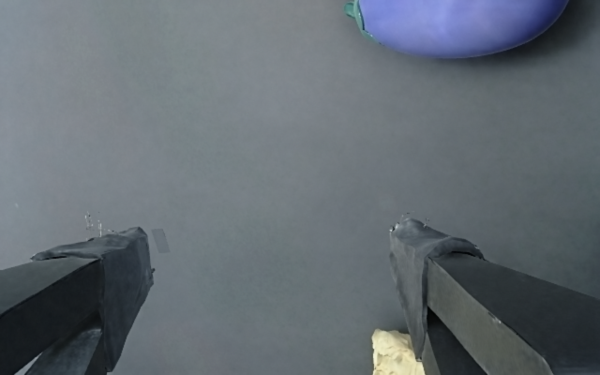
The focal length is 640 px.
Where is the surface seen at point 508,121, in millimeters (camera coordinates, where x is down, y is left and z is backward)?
(-23, -73, -224)

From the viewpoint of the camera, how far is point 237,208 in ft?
1.012

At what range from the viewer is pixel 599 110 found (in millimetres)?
207

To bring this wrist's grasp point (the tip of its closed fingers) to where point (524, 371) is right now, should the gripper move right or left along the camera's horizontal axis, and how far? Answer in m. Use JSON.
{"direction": "right", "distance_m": 0.034}

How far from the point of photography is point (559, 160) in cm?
21.9

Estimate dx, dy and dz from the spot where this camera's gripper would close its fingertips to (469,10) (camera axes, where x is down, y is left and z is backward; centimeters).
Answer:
(-6.1, -5.5, -3.8)

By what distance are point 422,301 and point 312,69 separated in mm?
161

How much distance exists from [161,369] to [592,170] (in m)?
0.275

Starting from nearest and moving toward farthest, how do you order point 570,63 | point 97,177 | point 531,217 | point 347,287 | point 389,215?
point 570,63
point 531,217
point 389,215
point 347,287
point 97,177

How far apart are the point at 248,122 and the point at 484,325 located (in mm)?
210

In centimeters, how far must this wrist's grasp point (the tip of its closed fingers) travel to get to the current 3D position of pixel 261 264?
17.0

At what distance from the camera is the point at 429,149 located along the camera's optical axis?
9.59 inches

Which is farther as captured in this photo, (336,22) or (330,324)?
(330,324)

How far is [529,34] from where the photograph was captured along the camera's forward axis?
18.5cm

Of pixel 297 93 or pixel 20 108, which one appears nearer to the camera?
pixel 297 93

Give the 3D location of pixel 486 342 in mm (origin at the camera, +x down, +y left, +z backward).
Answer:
(22, -26, -90)

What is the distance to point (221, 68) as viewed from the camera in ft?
0.942

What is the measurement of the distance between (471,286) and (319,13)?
175 mm

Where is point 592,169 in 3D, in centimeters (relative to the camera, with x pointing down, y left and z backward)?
(-0.6, -9.8, -21.4)

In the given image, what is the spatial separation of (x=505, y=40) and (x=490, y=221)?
0.255 feet

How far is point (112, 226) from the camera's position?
36.7 cm

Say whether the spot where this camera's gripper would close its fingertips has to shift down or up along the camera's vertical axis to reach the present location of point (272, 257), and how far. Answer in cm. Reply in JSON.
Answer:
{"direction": "down", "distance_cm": 2.3}

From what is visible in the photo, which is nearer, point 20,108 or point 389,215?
point 389,215

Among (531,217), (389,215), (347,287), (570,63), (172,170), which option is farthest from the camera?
(172,170)

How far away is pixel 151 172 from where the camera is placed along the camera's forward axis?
13.17 inches

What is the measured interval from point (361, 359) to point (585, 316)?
0.220 m

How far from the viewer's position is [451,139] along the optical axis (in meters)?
0.238
